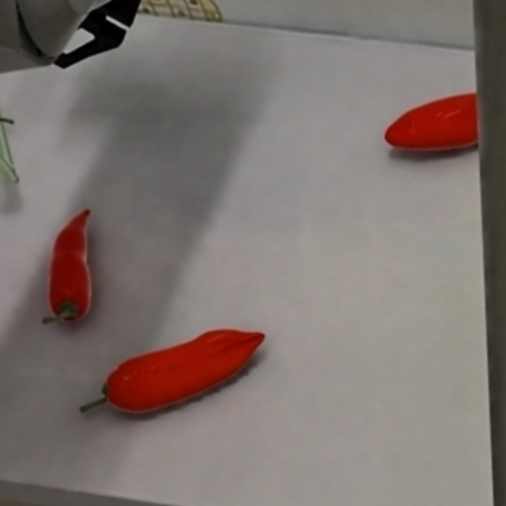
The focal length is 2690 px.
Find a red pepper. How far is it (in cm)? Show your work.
Position in the image: (423, 134)
Edges: (428, 103), (435, 150)
Apparent size = √((435 − 428)² + (150 − 103)²) = 48 px
Physical size ≈ 4.1 cm
Distance from the camera = focal length × physical size / apparent size = 2690 × 4.1 / 48 = 229.8 cm
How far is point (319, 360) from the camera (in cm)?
215.1
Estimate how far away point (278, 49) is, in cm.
248.3
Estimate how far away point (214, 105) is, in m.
2.423
